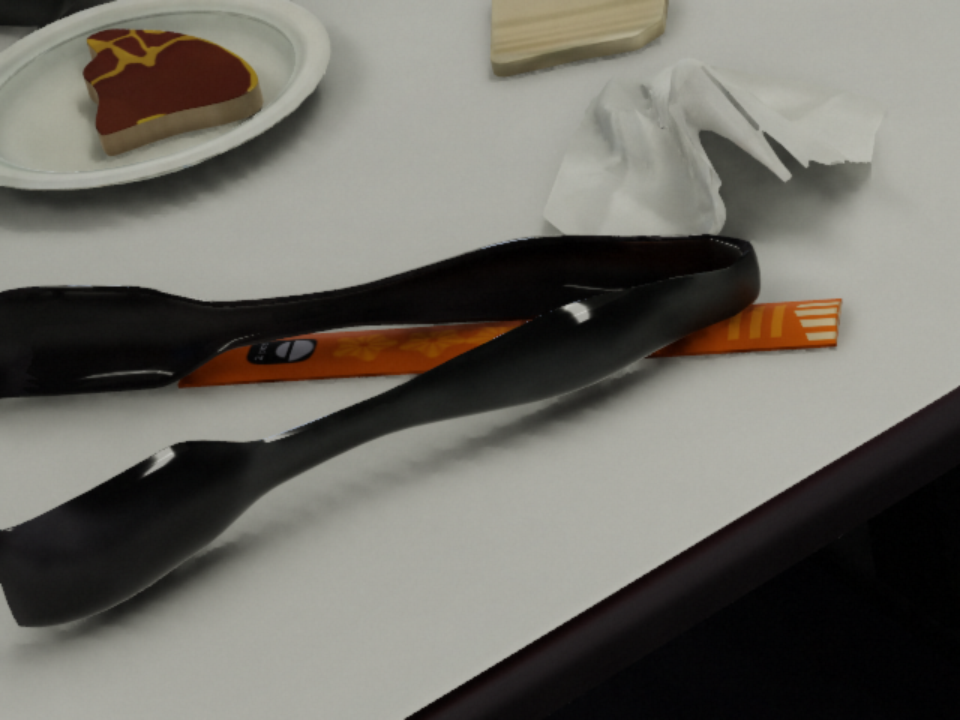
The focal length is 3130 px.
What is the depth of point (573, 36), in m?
1.195
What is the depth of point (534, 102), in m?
1.173
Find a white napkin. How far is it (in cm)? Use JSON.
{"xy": [660, 159], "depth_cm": 110.5}
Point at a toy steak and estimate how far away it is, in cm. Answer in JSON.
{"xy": [191, 80], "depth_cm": 121.0}
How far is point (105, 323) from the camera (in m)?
1.059
